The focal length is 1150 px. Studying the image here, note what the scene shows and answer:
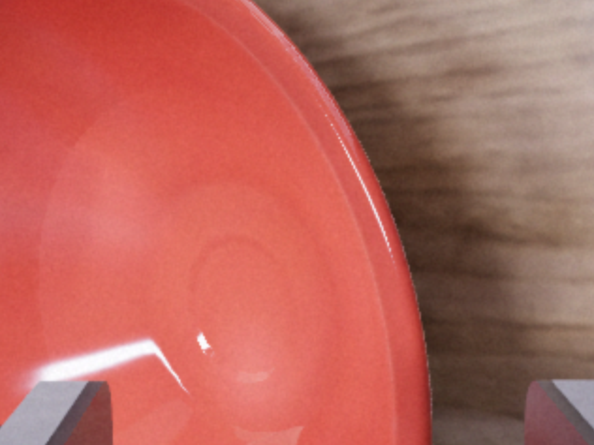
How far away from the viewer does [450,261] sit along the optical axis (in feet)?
0.760

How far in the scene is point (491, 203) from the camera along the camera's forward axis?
0.224 metres

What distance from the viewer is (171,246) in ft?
0.903

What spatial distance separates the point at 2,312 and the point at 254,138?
8.8cm

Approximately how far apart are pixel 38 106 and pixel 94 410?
6.31 inches

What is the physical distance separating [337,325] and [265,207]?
31mm

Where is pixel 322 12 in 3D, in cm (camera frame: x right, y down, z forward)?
(0.5, -4.5, 24.4)

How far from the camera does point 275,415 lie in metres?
0.261

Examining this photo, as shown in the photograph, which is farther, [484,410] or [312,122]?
[484,410]

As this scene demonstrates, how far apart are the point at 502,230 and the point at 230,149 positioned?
6.3 centimetres

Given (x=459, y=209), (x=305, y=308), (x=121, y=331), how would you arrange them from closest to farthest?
(x=459, y=209), (x=305, y=308), (x=121, y=331)

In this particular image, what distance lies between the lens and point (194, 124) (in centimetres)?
25.0

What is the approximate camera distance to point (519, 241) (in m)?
0.221

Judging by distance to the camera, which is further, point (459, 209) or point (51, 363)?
point (51, 363)

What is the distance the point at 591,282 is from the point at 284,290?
7.1 centimetres

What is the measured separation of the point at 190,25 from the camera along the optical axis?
0.701ft

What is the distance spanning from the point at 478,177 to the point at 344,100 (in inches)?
1.41

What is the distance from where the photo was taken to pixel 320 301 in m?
0.247

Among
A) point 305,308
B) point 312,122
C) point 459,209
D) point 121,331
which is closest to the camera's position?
point 312,122

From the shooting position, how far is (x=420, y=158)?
0.764 feet

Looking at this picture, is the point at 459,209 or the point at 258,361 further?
the point at 258,361

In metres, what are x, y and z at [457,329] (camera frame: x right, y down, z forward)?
(0.033, 0.022, 0.233)

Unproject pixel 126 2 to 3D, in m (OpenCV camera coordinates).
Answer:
(-0.033, -0.043, 0.222)
